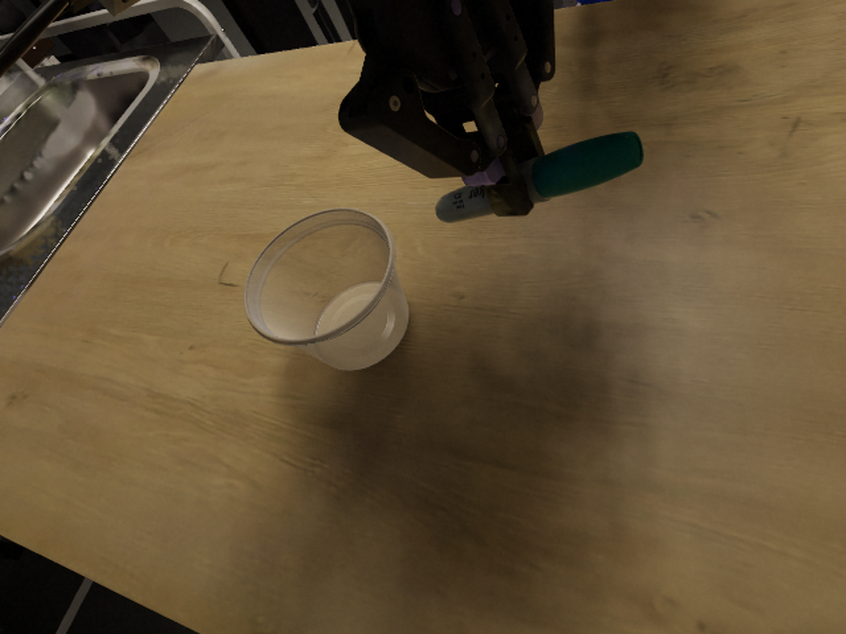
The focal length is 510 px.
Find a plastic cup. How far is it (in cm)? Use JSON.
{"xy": [295, 291], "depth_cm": 41.2}
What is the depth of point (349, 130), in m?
0.197
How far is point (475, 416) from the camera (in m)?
0.346
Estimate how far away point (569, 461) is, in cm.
31.2
